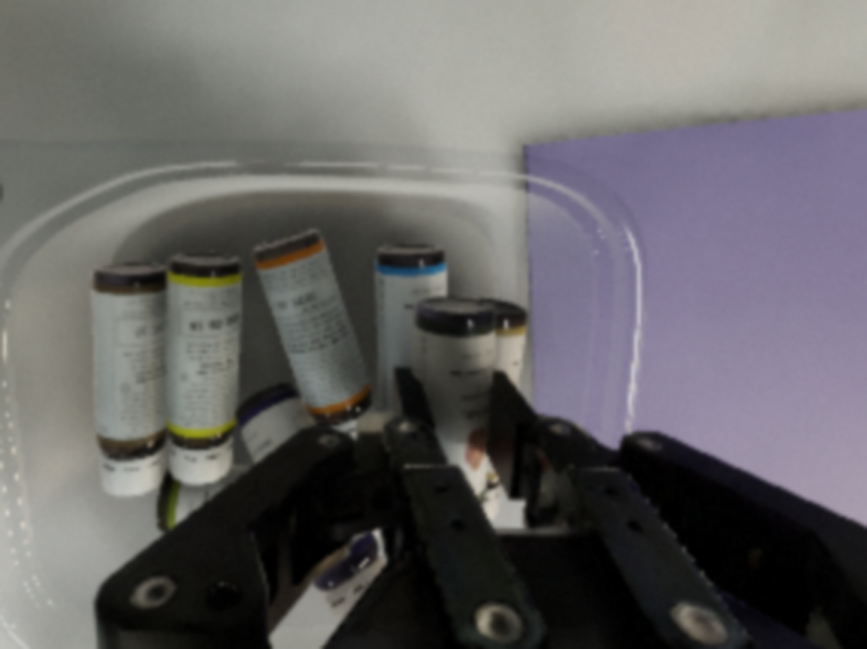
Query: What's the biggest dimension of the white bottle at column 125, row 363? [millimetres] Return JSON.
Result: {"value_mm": 65}
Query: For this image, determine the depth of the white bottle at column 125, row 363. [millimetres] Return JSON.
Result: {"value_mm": 171}
